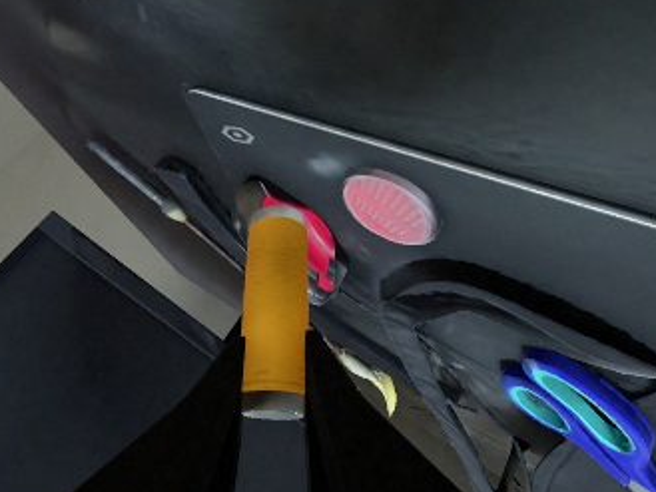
**The pink disc @ (397, 202) is how far from the camera?**
21.0 cm

**which is nearer, the orange thread spool @ (272, 281) or the blue scissors @ (629, 445)**
the orange thread spool

**Determine whether pixel (38, 144) is positioned farther from the camera than pixel (507, 285).**
yes

**Say the depth of pixel (48, 244).**
33.0 cm

**Estimate how far from the lens pixel (298, 411) is.**
10.3 cm

**Estimate depth: pixel (324, 359).**
9.0 cm

**Pixel (166, 337) — depth?**
37.2 cm

